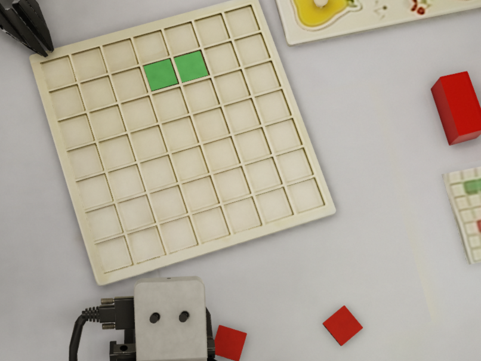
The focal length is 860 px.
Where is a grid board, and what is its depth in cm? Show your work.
Location: (130, 184)
Endpoints: (63, 171), (295, 101)
Span in the image = √((295 − 63)² + (171 − 101)²) = 242 px
Real span ≈ 21.5 cm
Depth = focal length × real span / span in the image = 860 × 21.5 / 242 = 76.4 cm
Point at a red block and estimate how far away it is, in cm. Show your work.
Location: (465, 125)
Endpoints: (447, 75), (469, 140)
Span in the image = √((469 − 447)² + (140 − 75)²) = 69 px
Real span ≈ 6.1 cm
Depth = focal length × real span / span in the image = 860 × 6.1 / 69 = 76.0 cm
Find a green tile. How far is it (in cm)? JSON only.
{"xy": [191, 61], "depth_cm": 77.5}
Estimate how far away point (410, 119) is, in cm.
77.9
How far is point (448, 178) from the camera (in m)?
0.764
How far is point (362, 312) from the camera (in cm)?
73.4
